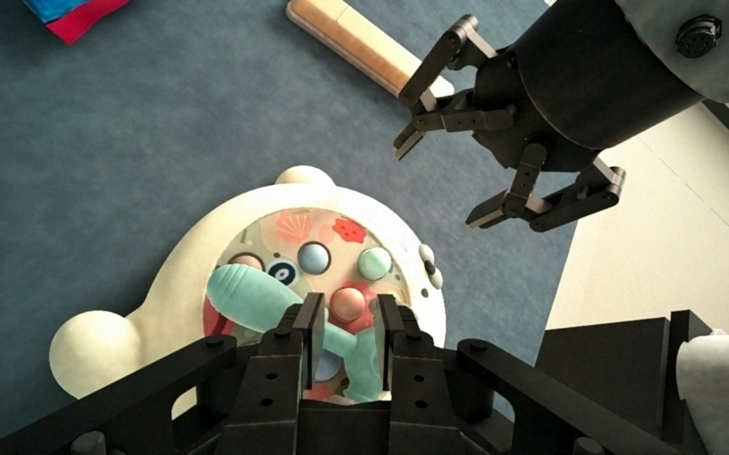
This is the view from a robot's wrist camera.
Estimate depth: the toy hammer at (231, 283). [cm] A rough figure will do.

19

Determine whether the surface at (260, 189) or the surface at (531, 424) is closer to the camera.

surface at (531, 424)

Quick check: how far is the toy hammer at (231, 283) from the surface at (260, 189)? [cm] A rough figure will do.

9

